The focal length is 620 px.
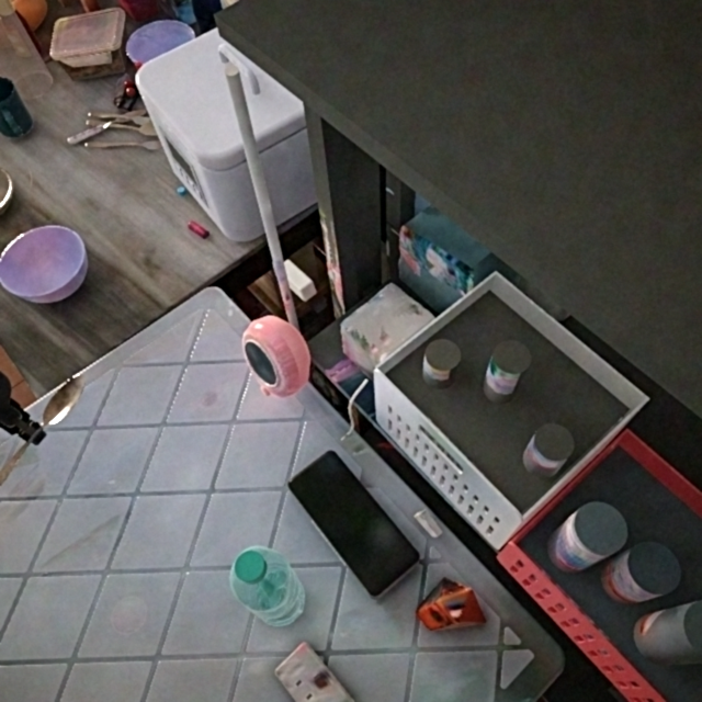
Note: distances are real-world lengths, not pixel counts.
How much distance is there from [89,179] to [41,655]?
865mm

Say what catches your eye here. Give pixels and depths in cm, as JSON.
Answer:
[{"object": "white basket", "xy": [495, 396], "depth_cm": 70.9}, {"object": "metal spoon", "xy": [67, 397], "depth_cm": 91.5}, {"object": "black rectangular slab", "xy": [338, 487], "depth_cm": 87.3}, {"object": "food box lid", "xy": [97, 40], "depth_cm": 133.7}, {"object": "power strip", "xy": [299, 675], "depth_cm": 77.2}]

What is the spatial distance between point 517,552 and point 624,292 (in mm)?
440

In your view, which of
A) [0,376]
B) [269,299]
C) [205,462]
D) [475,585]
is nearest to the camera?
[0,376]

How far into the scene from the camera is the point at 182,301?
110.6cm

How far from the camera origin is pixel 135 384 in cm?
102.2

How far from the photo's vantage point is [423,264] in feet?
2.917

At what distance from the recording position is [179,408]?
99.6cm

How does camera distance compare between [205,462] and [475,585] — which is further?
[205,462]

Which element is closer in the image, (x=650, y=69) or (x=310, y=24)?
(x=650, y=69)

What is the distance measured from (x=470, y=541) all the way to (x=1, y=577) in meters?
0.879

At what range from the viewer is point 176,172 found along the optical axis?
120.6cm

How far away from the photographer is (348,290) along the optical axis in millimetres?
966

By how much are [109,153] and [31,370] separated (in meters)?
0.496

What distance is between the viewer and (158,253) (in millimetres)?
1151

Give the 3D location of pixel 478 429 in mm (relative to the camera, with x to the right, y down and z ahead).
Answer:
(145, 89, 708)

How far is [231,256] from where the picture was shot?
113.9 cm

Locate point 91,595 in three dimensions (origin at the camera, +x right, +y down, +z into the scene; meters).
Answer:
(-0.357, 0.335, 0.858)
